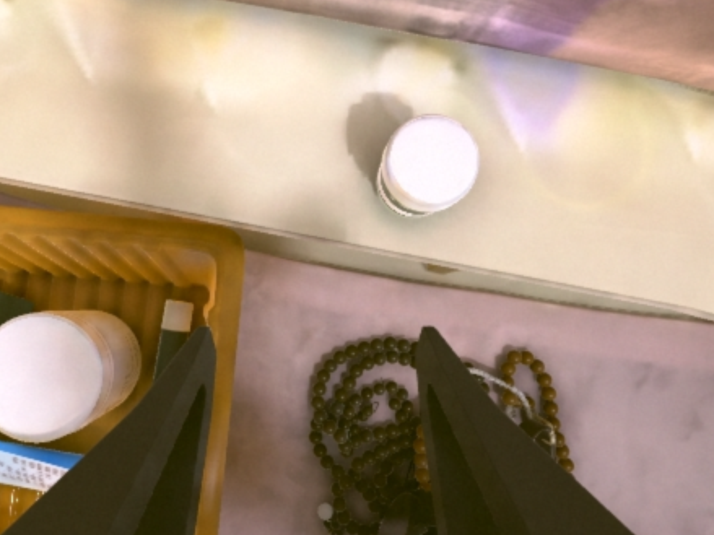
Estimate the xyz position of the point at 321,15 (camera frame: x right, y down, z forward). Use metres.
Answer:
(-0.015, -0.099, 0.176)

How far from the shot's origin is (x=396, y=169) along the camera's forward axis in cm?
14.9

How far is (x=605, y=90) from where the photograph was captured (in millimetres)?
197

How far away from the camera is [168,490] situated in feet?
0.341

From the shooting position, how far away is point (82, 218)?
0.645ft

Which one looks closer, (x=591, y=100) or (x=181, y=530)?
(x=181, y=530)

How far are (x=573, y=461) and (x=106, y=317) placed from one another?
28.4cm

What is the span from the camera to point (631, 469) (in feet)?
0.922

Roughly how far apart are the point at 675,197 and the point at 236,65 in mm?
187

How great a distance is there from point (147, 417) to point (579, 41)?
18.5 centimetres

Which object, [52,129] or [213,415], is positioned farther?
[213,415]

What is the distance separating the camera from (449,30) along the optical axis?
0.577 feet

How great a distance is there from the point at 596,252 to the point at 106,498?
0.612 feet

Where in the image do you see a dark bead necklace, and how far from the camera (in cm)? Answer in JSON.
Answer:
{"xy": [321, 421], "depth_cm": 25.1}

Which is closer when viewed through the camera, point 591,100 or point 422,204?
point 422,204

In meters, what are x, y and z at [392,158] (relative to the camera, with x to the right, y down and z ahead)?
(0.011, -0.036, 0.150)

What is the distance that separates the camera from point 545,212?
18.9 cm

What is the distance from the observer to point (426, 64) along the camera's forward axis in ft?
0.621
